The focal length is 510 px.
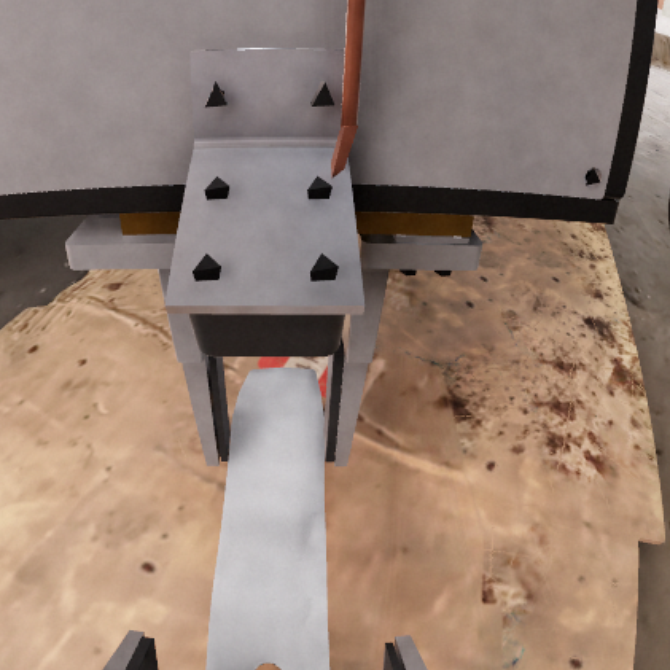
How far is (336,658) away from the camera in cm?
15.9

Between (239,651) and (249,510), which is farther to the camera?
(249,510)

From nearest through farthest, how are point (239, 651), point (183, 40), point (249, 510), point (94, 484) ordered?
point (183, 40)
point (239, 651)
point (249, 510)
point (94, 484)

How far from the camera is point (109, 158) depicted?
0.278ft

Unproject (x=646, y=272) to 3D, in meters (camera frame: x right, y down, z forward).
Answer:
(0.268, -0.049, 0.381)

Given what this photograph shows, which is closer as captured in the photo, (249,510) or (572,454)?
(249,510)

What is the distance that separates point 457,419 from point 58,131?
0.722 feet

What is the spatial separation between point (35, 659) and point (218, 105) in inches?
7.88

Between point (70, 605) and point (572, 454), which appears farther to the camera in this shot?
point (572, 454)

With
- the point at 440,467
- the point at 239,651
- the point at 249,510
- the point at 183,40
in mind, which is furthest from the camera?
the point at 440,467

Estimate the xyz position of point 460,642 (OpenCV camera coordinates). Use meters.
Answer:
(0.048, 0.115, 0.164)

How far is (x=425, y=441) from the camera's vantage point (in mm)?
242

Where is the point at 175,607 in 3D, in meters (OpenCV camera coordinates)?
(-0.059, 0.106, 0.171)

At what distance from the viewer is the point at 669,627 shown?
0.610 ft

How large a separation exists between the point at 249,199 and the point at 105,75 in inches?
1.43

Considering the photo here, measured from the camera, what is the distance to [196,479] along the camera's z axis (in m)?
0.215

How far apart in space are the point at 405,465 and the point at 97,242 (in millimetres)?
176

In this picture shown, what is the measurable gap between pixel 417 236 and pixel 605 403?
21.0 centimetres

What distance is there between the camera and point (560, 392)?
262 mm

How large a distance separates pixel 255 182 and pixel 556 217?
0.063 meters

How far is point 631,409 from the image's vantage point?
0.252 meters

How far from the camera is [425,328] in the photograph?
0.299 metres

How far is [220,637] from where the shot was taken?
0.120 m
